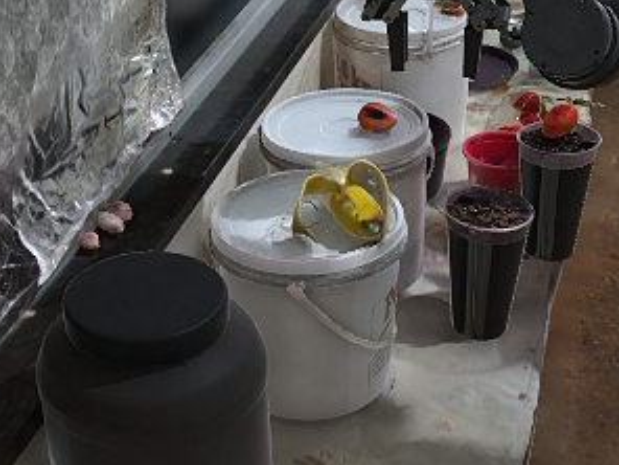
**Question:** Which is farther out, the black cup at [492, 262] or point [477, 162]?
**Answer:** point [477, 162]

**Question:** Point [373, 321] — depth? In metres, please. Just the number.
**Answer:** 1.20

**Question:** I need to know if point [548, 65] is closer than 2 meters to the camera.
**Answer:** yes

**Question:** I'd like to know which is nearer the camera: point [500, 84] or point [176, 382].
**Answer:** point [176, 382]

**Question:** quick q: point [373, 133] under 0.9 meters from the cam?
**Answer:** no

